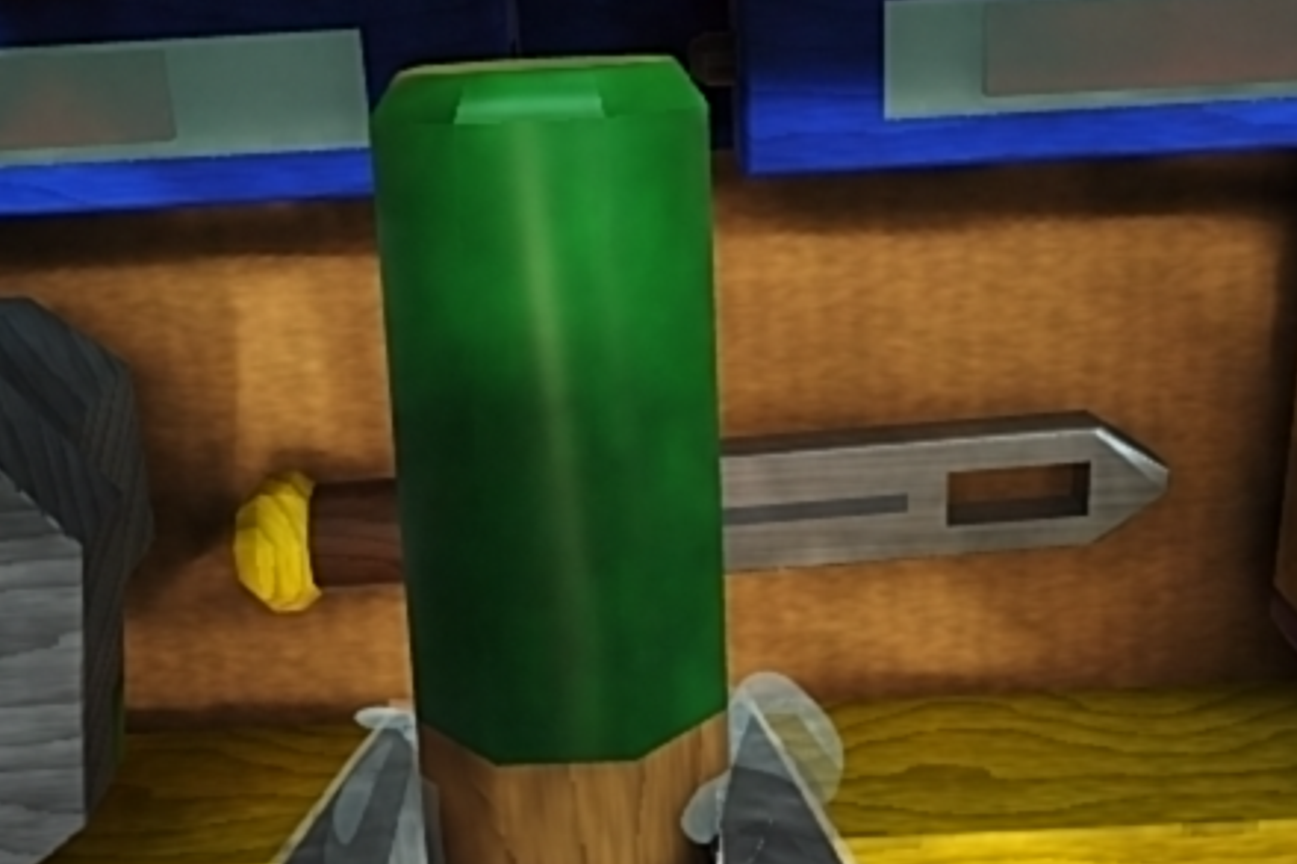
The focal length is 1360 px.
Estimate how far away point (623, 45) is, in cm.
17.3
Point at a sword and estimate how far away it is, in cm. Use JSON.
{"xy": [767, 505], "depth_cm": 20.1}
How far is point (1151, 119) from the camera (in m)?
0.158
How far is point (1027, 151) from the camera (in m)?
0.159
